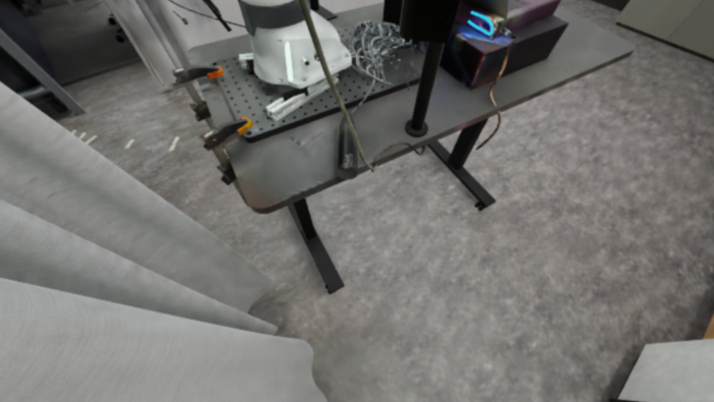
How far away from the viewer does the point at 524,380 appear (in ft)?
3.448

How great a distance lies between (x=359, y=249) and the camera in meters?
1.350

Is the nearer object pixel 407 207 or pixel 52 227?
pixel 52 227

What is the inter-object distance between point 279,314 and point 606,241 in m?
1.728

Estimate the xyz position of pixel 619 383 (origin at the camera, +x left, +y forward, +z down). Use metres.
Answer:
(-1.073, 1.047, 0.743)

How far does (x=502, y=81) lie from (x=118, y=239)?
952 millimetres

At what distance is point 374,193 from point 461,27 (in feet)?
3.225

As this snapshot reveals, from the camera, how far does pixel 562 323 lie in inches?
46.04

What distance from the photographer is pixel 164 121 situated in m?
1.841

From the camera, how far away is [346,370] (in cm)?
106.4

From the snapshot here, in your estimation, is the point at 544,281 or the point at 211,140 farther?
the point at 544,281

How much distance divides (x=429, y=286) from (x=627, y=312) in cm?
91.6

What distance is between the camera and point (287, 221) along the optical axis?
4.705 feet

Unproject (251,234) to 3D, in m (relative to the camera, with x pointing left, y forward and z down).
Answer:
(0.544, 1.389, 0.175)

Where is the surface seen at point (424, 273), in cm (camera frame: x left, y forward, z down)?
(-33.3, 128.7, 35.4)

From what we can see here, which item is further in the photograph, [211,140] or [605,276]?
[605,276]

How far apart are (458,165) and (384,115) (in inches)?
40.36

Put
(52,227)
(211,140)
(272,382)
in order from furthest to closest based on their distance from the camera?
(272,382)
(211,140)
(52,227)

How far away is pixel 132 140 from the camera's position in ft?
5.697

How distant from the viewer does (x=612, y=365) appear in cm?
108.0

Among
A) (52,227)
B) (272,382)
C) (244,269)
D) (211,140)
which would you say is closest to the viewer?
(52,227)

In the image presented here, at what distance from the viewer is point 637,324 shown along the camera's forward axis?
1170mm

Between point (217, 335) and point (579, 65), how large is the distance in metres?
1.062
